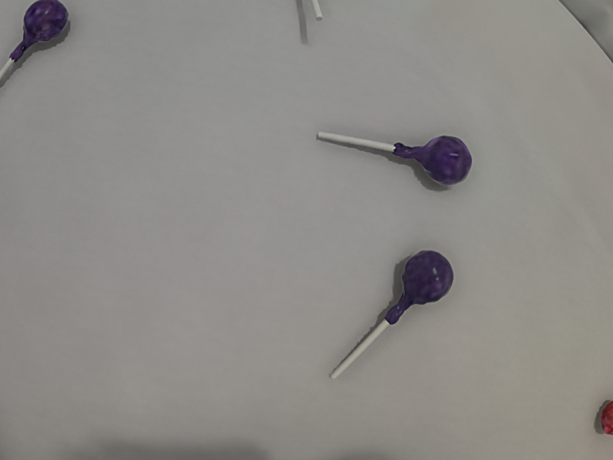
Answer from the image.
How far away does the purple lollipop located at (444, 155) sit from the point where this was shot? Roughly 197 millimetres.
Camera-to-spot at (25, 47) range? Roughly 175 millimetres.
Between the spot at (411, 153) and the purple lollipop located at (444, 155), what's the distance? Roughly 18 millimetres.
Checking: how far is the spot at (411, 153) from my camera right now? Roughly 206 millimetres.
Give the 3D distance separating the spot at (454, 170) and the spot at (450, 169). Roughly 2 millimetres.
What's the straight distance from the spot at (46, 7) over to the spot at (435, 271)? Roughly 245 millimetres.
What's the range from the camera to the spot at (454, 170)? Roughly 199 millimetres.
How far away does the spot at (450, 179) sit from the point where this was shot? Roughly 203 millimetres.
